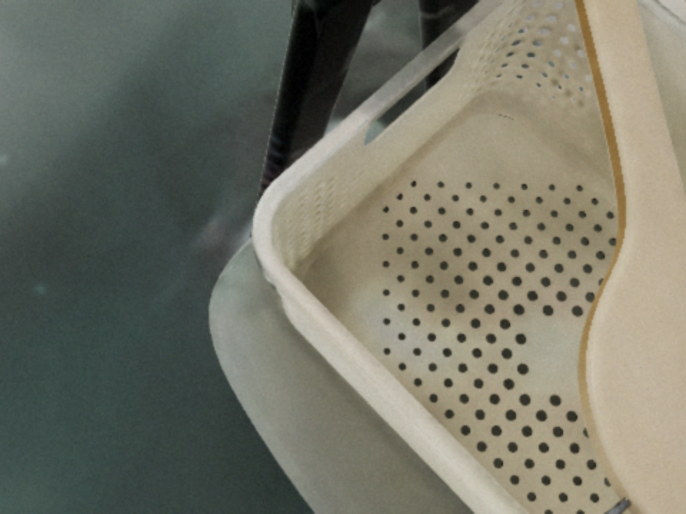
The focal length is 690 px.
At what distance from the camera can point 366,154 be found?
1.300 feet

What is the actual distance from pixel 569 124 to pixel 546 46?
0.066 metres

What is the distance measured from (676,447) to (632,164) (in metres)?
0.096

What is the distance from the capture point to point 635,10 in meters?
0.276

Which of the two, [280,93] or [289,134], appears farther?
[289,134]

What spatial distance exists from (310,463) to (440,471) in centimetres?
8.3

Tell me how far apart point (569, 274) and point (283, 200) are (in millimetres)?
238

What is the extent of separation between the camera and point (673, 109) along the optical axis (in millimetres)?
419

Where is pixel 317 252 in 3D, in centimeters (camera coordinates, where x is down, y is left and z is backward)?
(-0.3, 1.7, -46.9)

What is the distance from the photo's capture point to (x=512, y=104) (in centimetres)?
51.4

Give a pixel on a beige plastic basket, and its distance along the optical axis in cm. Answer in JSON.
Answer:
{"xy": [409, 149], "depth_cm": 46.9}

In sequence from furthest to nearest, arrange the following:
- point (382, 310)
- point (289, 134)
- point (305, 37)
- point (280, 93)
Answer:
point (382, 310) → point (289, 134) → point (280, 93) → point (305, 37)

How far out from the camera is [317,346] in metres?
0.425

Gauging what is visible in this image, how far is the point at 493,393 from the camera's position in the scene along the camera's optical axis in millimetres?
456

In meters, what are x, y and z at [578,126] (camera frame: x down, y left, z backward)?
(-0.091, -0.163, -0.490)

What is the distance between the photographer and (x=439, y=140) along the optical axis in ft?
1.644

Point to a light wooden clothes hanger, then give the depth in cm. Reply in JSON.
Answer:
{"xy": [682, 389], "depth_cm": 21.6}

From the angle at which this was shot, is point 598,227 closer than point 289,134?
No

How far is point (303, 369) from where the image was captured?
17.73 inches
